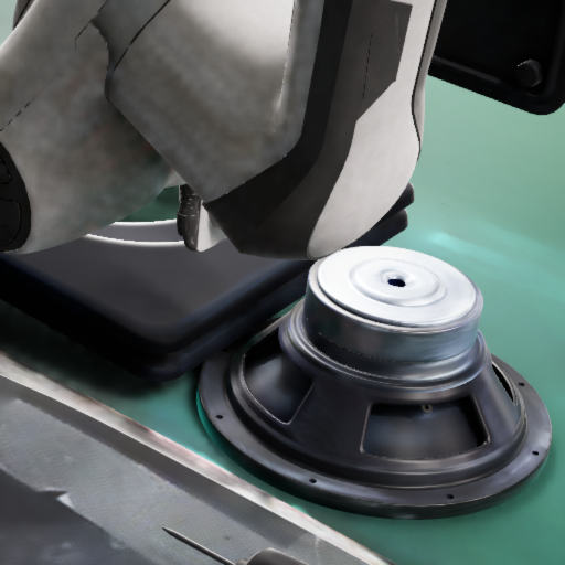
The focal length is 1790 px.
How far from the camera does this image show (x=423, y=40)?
663 mm

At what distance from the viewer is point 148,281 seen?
1.03m

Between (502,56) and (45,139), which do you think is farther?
(502,56)

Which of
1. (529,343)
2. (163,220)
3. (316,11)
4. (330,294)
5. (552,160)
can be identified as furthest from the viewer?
(552,160)

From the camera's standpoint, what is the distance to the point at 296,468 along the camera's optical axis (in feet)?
3.19

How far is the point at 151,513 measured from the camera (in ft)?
2.97

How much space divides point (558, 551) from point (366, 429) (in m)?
0.12

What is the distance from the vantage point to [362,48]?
2.055 ft

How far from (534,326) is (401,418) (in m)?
0.22

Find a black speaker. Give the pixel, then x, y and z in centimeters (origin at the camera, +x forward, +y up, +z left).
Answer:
(438, 405), at (99.6, -6.9, -8.7)

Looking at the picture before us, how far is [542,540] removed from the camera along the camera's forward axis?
96.0 centimetres

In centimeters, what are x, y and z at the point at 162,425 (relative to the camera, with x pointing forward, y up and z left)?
(101.1, -8.1, 6.8)

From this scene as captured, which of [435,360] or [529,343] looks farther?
[529,343]

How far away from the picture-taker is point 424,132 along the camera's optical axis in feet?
4.71

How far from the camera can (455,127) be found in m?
1.45

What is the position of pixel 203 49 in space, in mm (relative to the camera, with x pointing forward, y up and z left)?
(710, 93, 31)

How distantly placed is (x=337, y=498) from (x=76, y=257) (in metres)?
0.22

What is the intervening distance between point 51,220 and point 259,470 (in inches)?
10.37
